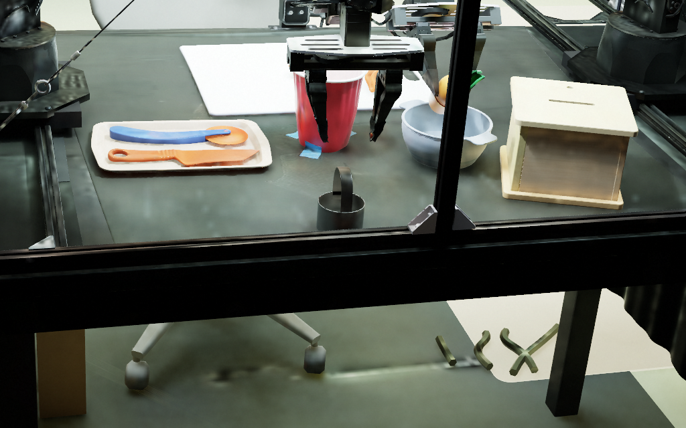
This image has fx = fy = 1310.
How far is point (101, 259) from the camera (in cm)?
141.8
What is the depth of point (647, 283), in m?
1.66
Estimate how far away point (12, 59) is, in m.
1.67
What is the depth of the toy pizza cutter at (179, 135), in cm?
171.8
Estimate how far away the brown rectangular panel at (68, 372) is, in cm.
234.7
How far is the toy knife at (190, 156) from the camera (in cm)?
165.4
